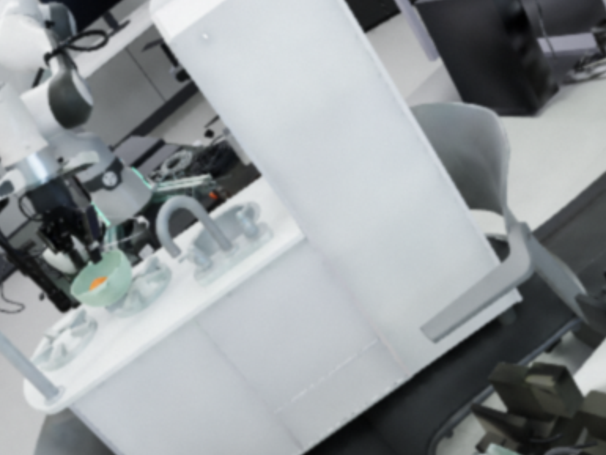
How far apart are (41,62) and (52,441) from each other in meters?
0.735

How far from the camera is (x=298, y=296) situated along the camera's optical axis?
4.907 ft

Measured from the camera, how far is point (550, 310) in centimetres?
161.1

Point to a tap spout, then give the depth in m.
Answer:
(211,229), 1.466 m

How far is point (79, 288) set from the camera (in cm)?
161.0

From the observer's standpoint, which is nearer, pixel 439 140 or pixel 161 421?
pixel 161 421

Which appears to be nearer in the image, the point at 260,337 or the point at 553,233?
the point at 260,337

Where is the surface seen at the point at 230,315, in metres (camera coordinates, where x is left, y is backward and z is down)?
(0.124, -1.476, 0.150)

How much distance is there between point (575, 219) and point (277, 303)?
92.3 centimetres

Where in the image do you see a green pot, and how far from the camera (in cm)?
(112, 287), 154.1 cm

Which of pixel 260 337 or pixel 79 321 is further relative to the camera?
pixel 79 321

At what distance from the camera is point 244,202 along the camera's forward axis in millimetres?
1660

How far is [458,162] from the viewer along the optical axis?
173.7 cm

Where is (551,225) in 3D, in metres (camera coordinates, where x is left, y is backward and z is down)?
(-0.601, -2.112, -0.004)

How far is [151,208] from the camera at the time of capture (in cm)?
236.3

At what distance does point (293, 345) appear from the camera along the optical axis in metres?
1.529

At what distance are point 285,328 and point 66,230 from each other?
1.421 feet

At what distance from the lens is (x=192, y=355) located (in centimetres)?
148.5

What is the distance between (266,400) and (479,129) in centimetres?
64.4
